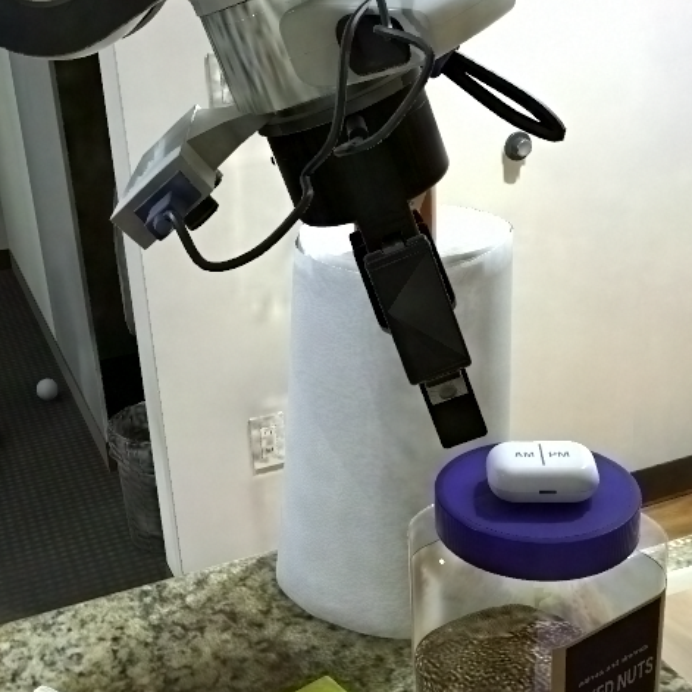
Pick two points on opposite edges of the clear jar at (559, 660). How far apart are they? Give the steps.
Physical span: about 14.1 cm
Edges: (412, 654), (660, 665)
Span in pixels = sqrt((660 - 412)^2 + (665 - 654)^2) = 248 px
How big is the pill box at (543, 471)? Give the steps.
Physical span: about 5.9 cm
Edges: (486, 471), (597, 471)
Span in pixels = 597 - 486 = 111 px
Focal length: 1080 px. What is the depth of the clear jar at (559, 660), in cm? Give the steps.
Distance = focal length * physical span / span in pixels = 1080 * 14.1 / 248 = 61.4 cm
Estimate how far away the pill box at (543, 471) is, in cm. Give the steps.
Distance = focal length * physical span / span in pixels = 1080 * 5.9 / 111 = 57.4 cm
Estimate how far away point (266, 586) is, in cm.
83.5
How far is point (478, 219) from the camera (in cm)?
73.1
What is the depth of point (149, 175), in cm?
44.4
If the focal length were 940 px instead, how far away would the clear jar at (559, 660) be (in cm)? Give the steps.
Distance = focal length * physical span / span in pixels = 940 * 14.1 / 248 = 53.4 cm
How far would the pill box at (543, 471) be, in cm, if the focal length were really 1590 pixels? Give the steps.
Distance = focal length * physical span / span in pixels = 1590 * 5.9 / 111 = 84.5 cm
